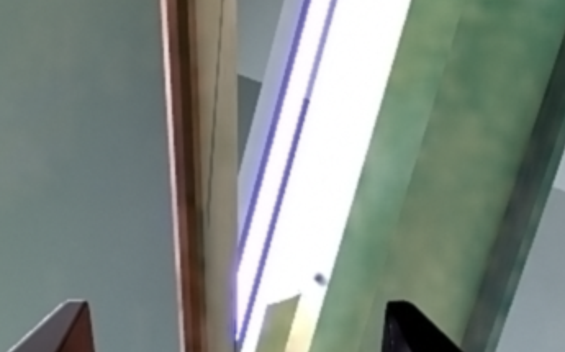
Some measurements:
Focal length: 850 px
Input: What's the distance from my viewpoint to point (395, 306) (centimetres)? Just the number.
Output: 10.5
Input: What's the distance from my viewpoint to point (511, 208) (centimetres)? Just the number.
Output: 79.4
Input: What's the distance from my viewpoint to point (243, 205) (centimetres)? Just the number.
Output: 118.8
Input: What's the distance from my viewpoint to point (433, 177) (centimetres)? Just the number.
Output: 61.2
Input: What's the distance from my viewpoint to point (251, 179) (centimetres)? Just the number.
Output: 117.8
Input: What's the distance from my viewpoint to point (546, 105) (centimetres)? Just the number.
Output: 77.1
